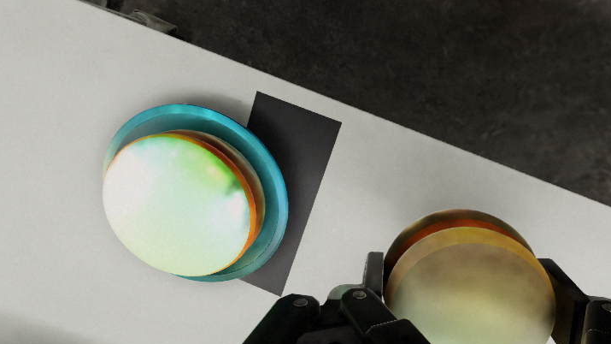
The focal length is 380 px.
Where along the depth axis is pixel [165, 17], counting from the camera? Measure in centimeters. Just the number.
103
how far the toy food at [167, 194] from pixel [555, 243]
Measure in centimeters. Just the number.
20
please estimate depth for pixel [555, 243]
Measure in centimeters. Just the number.
18
Give the depth of the toy food at [167, 194] relative to the camera. Measure in centimeters. Just the number.
19
Find the distance between pixel [608, 157] and the camera. Measure in centimeters. Just the number.
85
